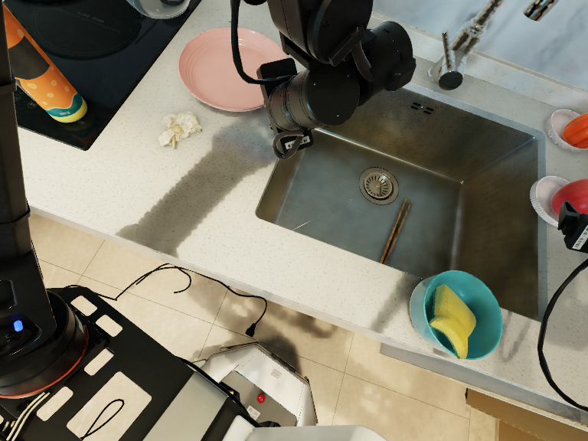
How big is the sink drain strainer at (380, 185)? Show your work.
True size ≈ 7.6 cm
Opposite edges: (364, 185), (391, 185)
Size in pixels = 391 − 364 = 27 px
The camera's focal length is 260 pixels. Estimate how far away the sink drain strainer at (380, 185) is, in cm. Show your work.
Distance from the camera = focal length × true size / size in pixels = 260 × 7.6 / 27 = 73.2 cm
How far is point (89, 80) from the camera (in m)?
0.447
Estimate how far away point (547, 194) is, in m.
0.493
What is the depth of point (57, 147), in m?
0.409
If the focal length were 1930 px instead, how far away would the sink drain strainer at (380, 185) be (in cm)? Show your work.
Distance from the camera = focal length × true size / size in pixels = 1930 × 7.6 / 27 = 543.3 cm
